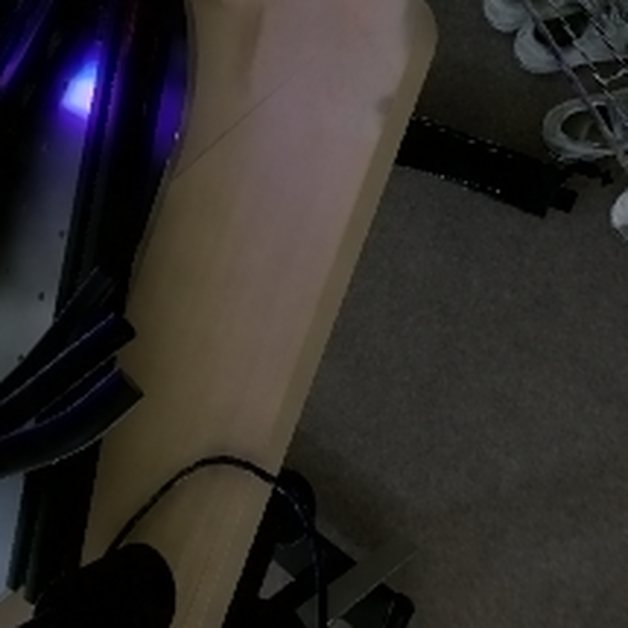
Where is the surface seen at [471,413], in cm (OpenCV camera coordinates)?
(27.1, 15.4, 108.7)

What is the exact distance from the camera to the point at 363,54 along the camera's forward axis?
0.280 metres

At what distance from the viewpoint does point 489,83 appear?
39.11 inches

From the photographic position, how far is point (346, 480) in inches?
49.08

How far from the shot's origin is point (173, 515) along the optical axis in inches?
14.54

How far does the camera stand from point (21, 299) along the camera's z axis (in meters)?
0.424

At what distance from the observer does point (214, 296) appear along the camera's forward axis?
0.343 m

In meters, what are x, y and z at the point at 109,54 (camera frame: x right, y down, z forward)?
(-0.106, -0.139, 0.332)

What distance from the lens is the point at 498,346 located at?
1.045 m

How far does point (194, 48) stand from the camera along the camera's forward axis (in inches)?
13.25

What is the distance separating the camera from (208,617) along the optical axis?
0.367 m
